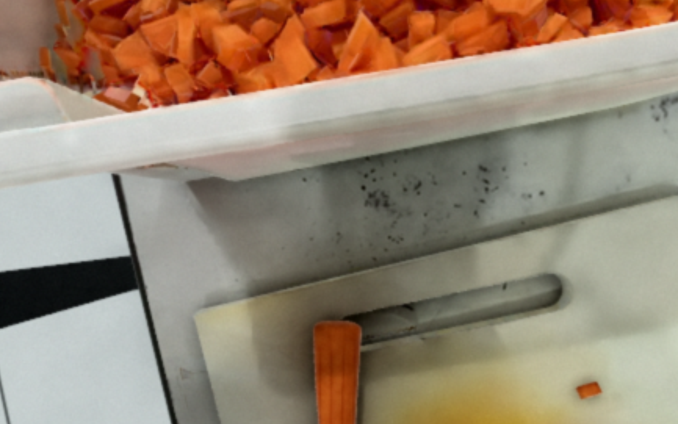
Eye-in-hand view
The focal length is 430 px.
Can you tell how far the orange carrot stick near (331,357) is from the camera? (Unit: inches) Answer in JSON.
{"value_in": 9.2}
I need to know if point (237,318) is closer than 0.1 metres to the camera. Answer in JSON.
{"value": false}
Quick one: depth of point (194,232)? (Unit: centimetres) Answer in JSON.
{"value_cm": 27.0}
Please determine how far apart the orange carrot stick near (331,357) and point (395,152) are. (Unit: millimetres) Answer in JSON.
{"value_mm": 130}
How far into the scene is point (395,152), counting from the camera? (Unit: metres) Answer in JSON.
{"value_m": 0.270}
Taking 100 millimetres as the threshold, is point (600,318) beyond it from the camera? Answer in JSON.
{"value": true}
